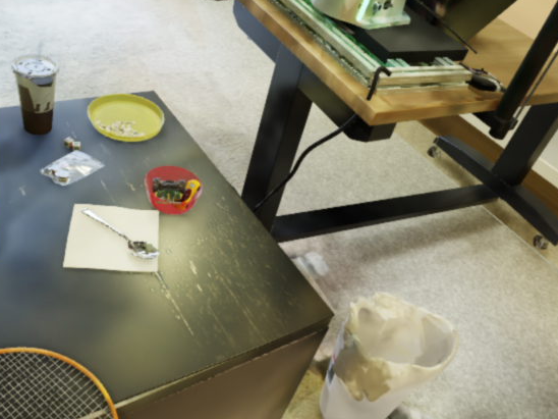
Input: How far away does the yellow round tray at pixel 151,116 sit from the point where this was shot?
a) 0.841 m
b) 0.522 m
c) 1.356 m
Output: c) 1.356 m
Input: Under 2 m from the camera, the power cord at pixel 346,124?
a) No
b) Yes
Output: b) Yes
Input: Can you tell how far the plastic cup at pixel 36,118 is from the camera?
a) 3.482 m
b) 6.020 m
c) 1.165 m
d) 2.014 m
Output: c) 1.165 m
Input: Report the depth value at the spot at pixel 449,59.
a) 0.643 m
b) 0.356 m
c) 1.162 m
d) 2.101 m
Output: c) 1.162 m
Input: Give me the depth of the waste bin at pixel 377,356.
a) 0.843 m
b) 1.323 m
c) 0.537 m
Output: b) 1.323 m
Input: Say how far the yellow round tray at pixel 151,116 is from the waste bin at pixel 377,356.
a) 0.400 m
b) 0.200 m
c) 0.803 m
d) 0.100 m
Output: c) 0.803 m
